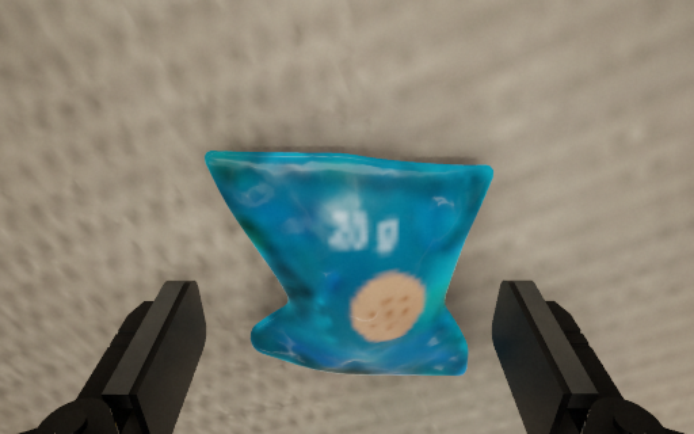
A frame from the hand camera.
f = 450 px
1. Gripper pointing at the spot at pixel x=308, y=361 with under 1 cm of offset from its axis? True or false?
false
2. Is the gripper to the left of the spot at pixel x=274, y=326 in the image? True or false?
false
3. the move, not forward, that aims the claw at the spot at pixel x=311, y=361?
left 1.2 cm and down 3.1 cm
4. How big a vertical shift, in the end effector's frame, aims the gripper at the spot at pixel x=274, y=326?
down 1.7 cm
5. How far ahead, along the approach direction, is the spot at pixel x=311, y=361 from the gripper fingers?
0.6 cm
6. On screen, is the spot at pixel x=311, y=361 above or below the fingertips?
below
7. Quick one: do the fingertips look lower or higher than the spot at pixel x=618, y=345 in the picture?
higher
